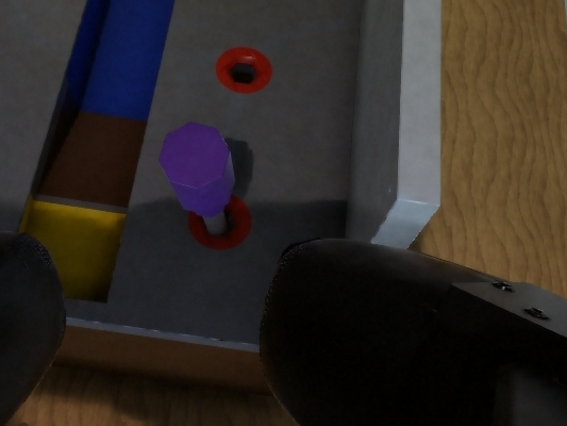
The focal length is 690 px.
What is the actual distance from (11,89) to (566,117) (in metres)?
0.243

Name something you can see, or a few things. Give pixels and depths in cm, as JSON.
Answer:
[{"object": "peg", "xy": [181, 159], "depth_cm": 14.4}]

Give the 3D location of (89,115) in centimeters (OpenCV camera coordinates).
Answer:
(-6.8, -3.4, 24.0)

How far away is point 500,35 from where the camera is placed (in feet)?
1.119

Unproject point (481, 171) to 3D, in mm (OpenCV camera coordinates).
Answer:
(86, -18, 305)

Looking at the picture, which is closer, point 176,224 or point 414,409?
point 414,409

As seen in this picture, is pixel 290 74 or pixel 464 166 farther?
pixel 464 166

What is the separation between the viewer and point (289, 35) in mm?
240

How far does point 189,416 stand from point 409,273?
0.627 feet

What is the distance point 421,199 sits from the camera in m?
0.153

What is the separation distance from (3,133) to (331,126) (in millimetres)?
102

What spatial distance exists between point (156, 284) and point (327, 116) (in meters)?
0.079

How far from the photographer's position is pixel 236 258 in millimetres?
202

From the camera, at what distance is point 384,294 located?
6.8cm

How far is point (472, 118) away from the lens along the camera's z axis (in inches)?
12.49

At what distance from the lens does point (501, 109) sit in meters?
0.322

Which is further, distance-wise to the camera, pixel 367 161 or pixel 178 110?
pixel 178 110

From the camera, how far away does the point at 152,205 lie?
0.205 meters
